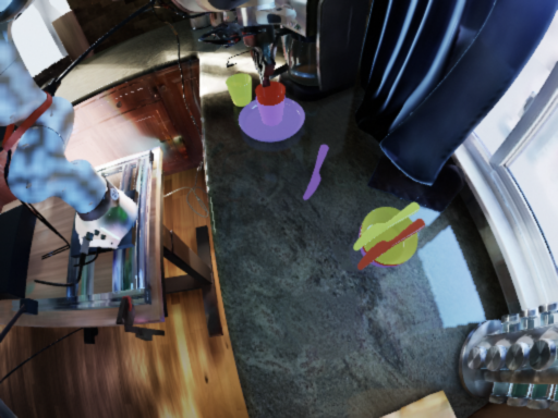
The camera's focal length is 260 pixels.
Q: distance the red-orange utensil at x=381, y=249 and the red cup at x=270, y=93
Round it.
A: approx. 49 cm
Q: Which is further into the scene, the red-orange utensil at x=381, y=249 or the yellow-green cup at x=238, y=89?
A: the yellow-green cup
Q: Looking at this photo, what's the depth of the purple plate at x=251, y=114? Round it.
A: approx. 72 cm
